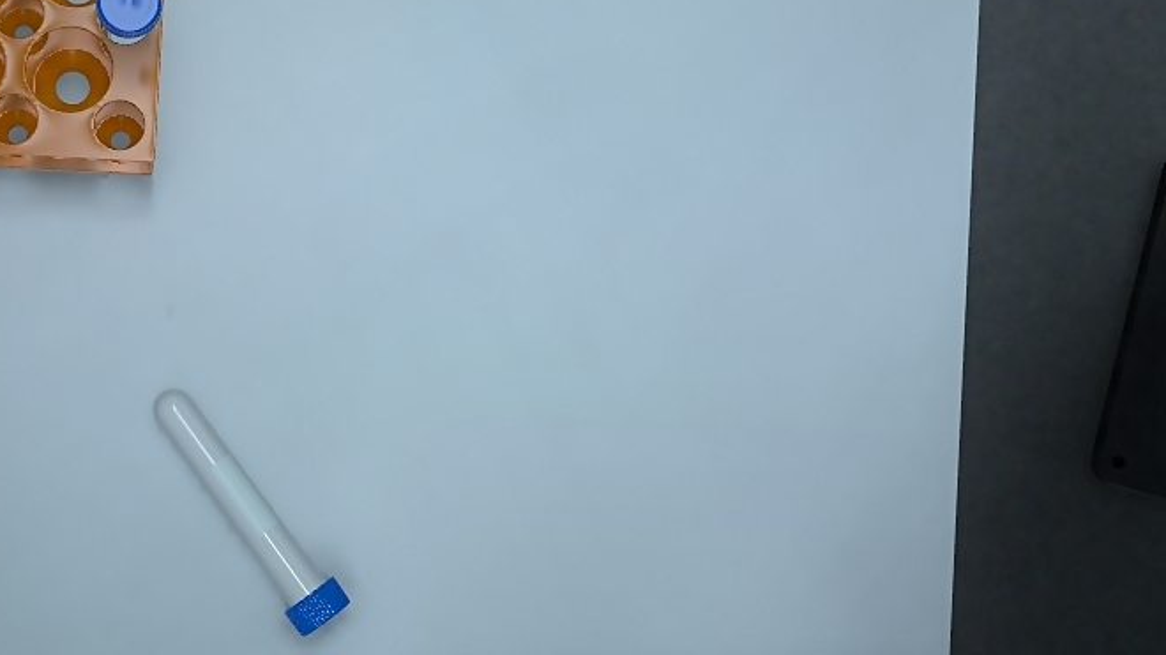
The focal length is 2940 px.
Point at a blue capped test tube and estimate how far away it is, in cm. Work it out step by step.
Location: (204, 447)
Edges: (162, 392), (308, 594)
Span in the image = sqrt((308 - 162)^2 + (594 - 392)^2) = 249 px
Actual span ≈ 8.9 cm
Depth = focal length * actual span / span in the image = 2940 * 8.9 / 249 = 105.1 cm
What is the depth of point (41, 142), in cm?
101.4
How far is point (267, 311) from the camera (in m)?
1.069
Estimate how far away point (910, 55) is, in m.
1.107
